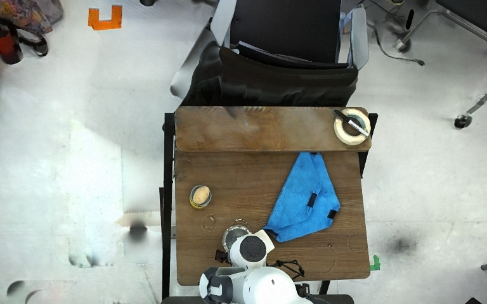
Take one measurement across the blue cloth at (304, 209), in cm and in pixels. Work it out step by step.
Physical size ~ 27.5 cm
Edge pixels: (289, 240), (325, 168)
Size in the image = sqrt((325 - 289)**2 + (240 - 168)**2) = 80 px
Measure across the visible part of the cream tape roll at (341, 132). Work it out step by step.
Physical size ~ 10.3 cm
Edge pixels: (334, 124), (360, 142)
Size in the image = sqrt((360 - 334)**2 + (142 - 124)**2) = 32 px
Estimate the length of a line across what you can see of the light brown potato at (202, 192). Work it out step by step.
Physical size ~ 6.1 cm
Edge pixels: (194, 201), (208, 188)
Size in the image = sqrt((208 - 194)**2 + (201 - 188)**2) = 19 px
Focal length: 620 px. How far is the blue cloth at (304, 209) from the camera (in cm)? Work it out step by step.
Depth = focal length * physical size / size in the image = 620 * 27.5 / 80 = 213.1 cm
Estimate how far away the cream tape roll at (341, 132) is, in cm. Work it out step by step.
Depth = focal length * physical size / size in the image = 620 * 10.3 / 32 = 199.6 cm
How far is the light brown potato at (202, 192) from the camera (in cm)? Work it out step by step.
Depth = focal length * physical size / size in the image = 620 * 6.1 / 19 = 199.1 cm
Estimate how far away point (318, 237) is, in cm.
203.1
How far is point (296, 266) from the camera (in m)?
1.99
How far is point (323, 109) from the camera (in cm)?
202.0
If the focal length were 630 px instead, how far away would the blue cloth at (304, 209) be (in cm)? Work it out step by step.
Depth = focal length * physical size / size in the image = 630 * 27.5 / 80 = 216.6 cm
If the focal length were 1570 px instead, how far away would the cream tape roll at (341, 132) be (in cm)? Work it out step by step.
Depth = focal length * physical size / size in the image = 1570 * 10.3 / 32 = 505.3 cm
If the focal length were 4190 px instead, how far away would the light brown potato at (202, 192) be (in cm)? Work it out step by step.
Depth = focal length * physical size / size in the image = 4190 * 6.1 / 19 = 1345.2 cm
